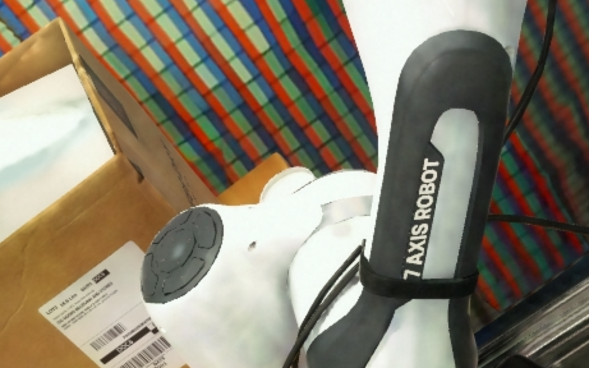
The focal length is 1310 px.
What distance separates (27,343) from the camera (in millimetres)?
1133

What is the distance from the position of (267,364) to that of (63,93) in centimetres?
46.7

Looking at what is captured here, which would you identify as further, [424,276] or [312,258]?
[312,258]

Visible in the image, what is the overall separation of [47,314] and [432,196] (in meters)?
0.54

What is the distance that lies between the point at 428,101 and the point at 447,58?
2.4 centimetres

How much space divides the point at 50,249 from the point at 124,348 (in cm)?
13.4

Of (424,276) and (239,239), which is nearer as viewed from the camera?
(424,276)

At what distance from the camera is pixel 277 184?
4.203 ft

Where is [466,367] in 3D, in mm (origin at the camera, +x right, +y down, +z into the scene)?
(99, 105, 747)

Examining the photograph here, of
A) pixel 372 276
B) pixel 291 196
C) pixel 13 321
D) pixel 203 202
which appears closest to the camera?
pixel 372 276

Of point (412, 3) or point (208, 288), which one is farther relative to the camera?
point (208, 288)

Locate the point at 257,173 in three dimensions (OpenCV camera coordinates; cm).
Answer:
(-4.2, -1.2, 147.6)

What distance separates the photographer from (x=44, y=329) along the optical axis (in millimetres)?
1131

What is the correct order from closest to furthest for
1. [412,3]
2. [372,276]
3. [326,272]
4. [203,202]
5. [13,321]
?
1. [412,3]
2. [372,276]
3. [326,272]
4. [13,321]
5. [203,202]

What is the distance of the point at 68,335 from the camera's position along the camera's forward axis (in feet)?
3.75

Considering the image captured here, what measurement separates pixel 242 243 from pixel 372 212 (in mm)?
114

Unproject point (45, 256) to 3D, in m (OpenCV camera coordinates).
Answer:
(-0.206, 0.060, 1.092)

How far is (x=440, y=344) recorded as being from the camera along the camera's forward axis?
0.73m

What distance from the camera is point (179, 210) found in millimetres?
1152

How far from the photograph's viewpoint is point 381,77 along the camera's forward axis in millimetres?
673

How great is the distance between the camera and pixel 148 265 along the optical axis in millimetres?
812

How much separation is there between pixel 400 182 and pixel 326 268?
0.377 ft

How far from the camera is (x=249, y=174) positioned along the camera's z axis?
1.48 m
